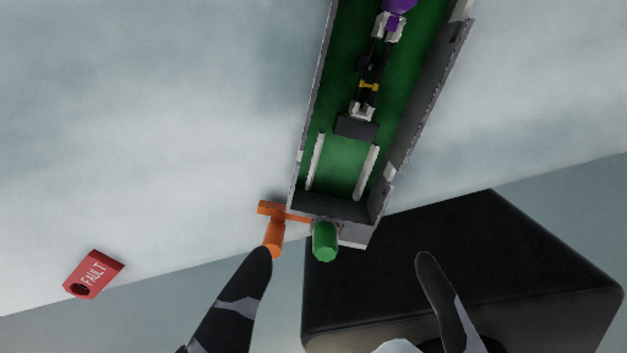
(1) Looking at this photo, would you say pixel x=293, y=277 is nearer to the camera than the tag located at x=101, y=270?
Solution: No
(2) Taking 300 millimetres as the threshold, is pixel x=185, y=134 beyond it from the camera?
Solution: No
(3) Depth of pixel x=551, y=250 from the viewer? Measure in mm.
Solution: 296 millimetres
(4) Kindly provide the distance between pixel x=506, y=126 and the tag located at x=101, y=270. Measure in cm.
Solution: 37.9 centimetres
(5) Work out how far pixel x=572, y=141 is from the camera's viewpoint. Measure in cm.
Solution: 16.8 centimetres
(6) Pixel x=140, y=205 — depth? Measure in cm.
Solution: 19.8 centimetres
